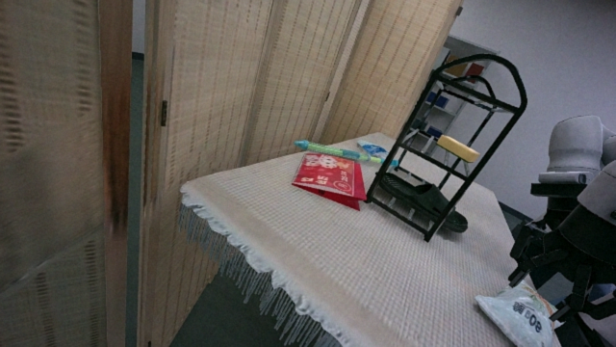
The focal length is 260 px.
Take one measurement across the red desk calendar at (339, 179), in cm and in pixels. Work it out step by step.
Physical size ≈ 18.7 cm
Edges: (299, 164), (364, 189)
Size in pixels = √((364 - 299)² + (189 - 164)²) = 70 px
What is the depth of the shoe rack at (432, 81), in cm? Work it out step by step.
Physical size ≈ 18.3 cm
Edges: (410, 114), (486, 162)
Size in pixels = √((486 - 410)² + (162 - 114)²) = 90 px
Depth = focal length × physical size / size in pixels = 260 × 18.3 / 90 = 52.9 cm
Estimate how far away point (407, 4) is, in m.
1.40
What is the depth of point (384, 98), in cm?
157.2
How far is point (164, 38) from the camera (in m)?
0.34
